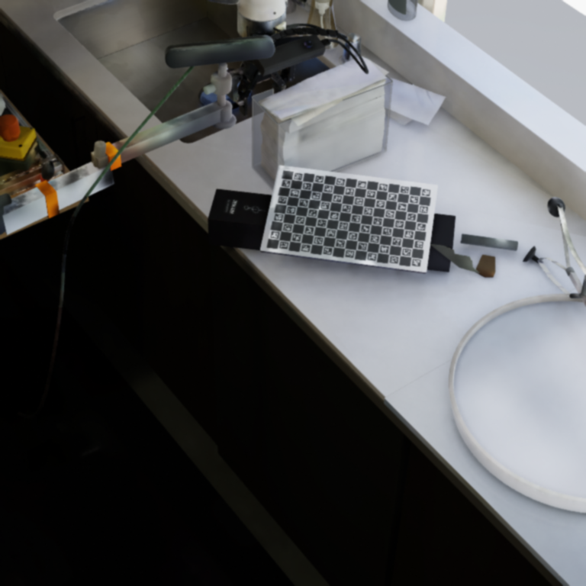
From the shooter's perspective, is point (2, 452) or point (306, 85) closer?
point (306, 85)

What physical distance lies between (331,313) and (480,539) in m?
0.470

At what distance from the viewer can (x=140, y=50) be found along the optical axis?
3.125 metres

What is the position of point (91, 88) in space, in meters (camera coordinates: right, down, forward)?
(-0.428, -0.434, 2.747)

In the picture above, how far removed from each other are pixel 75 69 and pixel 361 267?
840mm

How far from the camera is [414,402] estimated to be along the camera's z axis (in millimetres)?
2170

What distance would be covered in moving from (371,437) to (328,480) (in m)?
0.278

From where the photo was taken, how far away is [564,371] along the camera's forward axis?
2183 mm

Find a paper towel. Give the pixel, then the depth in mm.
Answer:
(322,88), 2469 mm

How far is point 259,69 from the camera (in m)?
2.296

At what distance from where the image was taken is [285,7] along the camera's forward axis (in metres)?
2.321

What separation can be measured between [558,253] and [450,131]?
395mm

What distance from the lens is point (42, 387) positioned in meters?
3.284

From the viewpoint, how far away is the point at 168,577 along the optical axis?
2.910m

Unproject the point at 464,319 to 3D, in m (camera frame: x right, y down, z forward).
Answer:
(0.305, 0.047, 2.304)

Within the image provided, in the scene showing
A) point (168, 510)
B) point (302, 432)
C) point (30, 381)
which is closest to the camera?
point (302, 432)

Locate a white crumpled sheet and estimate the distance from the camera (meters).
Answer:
(420,106), 2.666 meters

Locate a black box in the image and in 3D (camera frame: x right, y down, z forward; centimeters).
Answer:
[236,213], at (-10.5, -14.7, 238.7)

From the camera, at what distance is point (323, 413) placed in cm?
243.0

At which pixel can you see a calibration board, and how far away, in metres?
(323,223), 2.364 metres

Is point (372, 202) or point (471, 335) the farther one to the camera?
point (372, 202)
